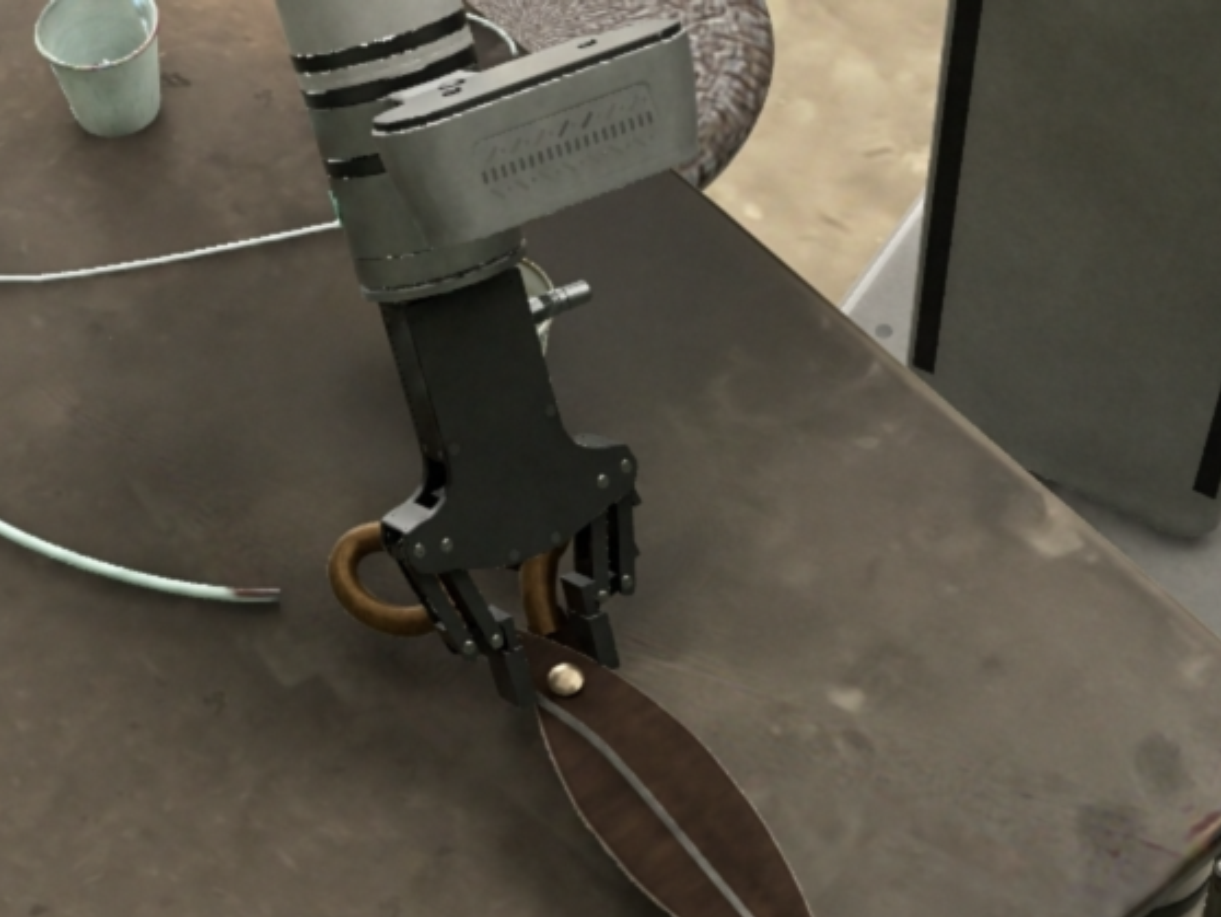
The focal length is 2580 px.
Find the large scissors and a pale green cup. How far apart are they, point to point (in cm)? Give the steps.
Large scissors: pixel (591, 749), depth ~ 88.4 cm
Pale green cup: pixel (82, 38), depth ~ 111.4 cm
Offset across the image ~ 36.4 cm
Depth offset = 111.4 - 88.4 = 23.0 cm
Distance = sqrt(offset across the image**2 + depth offset**2) = sqrt(36.4**2 + 23.0**2) = 43.1 cm
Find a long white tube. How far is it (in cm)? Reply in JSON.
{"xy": [82, 561], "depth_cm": 97.9}
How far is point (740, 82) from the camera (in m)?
1.540
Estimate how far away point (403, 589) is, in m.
0.975
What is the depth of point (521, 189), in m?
0.744
